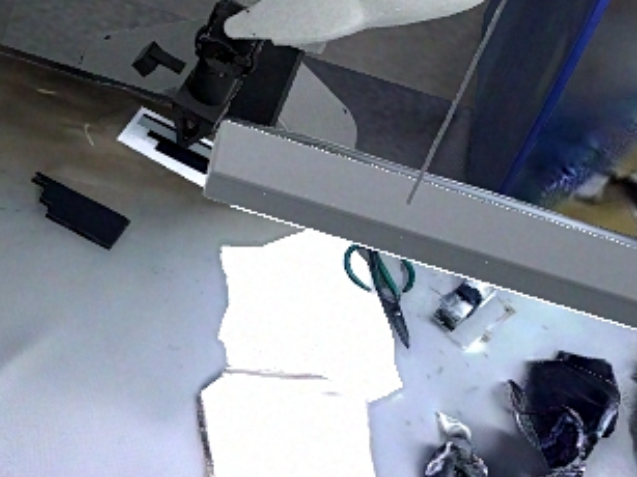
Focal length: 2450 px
Q: Depth-wise, which is further back, pixel x=194, y=384 or pixel x=579, y=195?
a. pixel x=194, y=384 b. pixel x=579, y=195
A: b. pixel x=579, y=195
Q: Find the depth of pixel x=445, y=467.
a. 155 centimeters b. 303 centimeters
A: b. 303 centimeters
Q: what depth is pixel x=442, y=54 at
a. 1088 centimeters b. 103 centimeters c. 226 centimeters d. 496 centimeters
A: d. 496 centimeters
Q: Is pixel x=492, y=146 nearer the camera than pixel x=90, y=125, or is it the reverse?
a. pixel x=90, y=125 b. pixel x=492, y=146
A: a. pixel x=90, y=125
Q: Distance of pixel x=445, y=467 relative to pixel x=579, y=195?
a. 169 centimeters b. 314 centimeters
A: a. 169 centimeters
